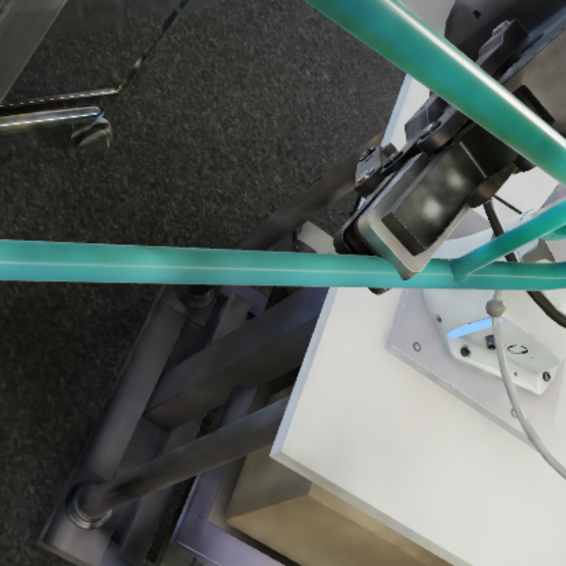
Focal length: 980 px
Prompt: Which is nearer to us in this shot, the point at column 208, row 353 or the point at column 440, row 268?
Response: The point at column 440, row 268.

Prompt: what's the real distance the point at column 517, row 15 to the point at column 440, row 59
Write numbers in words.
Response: Twenty centimetres.

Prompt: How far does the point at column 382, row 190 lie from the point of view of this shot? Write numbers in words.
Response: Twenty-eight centimetres.

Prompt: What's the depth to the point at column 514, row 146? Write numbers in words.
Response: Nineteen centimetres.

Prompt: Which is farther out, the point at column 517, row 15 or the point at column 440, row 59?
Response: The point at column 517, row 15.

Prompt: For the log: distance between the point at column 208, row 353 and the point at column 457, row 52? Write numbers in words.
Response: One hundred forty-two centimetres.

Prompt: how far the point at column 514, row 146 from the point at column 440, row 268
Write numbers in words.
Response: Nine centimetres.

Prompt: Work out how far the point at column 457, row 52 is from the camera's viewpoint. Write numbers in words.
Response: Sixteen centimetres.

